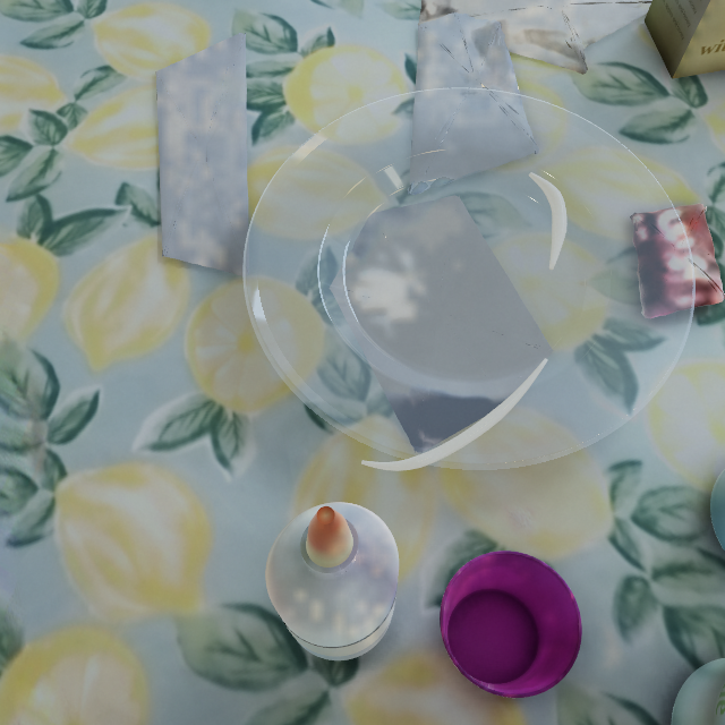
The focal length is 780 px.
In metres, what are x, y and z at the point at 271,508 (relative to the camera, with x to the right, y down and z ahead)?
(-0.044, 0.070, 0.374)

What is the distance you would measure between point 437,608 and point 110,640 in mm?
148

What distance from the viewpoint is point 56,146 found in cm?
47.4

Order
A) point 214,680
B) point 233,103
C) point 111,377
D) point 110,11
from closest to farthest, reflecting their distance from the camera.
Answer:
point 214,680 < point 111,377 < point 233,103 < point 110,11

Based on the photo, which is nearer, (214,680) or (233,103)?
(214,680)

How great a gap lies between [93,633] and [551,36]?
0.440m

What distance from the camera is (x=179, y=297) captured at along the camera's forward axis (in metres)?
0.426

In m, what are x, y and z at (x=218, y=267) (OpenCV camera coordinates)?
(-0.080, -0.053, 0.431)

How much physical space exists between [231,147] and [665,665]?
1.184ft

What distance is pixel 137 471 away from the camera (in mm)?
383

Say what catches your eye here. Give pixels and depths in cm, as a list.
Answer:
- white glue bottle (321, 551): 23.8 cm
- flat grey strip (203, 134): 47.3 cm
- purple cup (515, 614): 34.9 cm
- clear round dish (364, 284): 42.6 cm

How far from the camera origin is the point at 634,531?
0.367 meters

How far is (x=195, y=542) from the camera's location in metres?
0.368

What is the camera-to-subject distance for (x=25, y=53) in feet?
1.668

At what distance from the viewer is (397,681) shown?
1.115ft

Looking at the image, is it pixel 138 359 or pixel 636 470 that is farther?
pixel 138 359

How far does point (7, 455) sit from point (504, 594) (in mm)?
252

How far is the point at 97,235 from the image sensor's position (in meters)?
0.445
